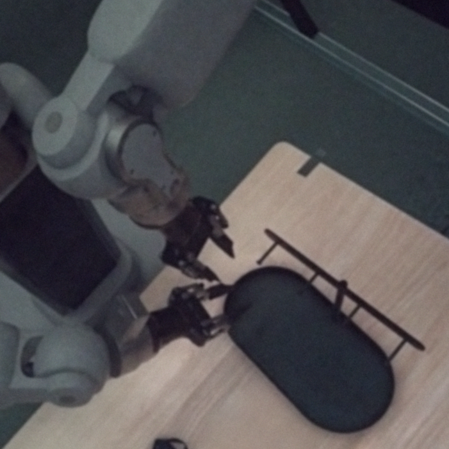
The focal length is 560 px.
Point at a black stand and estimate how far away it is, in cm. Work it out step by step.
Pixel: (348, 393)
Edges: (238, 278), (390, 404)
Apparent span = √((390 - 238)² + (404 - 278)²) = 197 px
Physical span ≈ 30.1 cm
Depth = focal length × physical span / apparent span = 560 × 30.1 / 197 = 85.6 cm
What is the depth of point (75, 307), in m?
1.288
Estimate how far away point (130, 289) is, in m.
1.354
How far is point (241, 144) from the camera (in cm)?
179.0
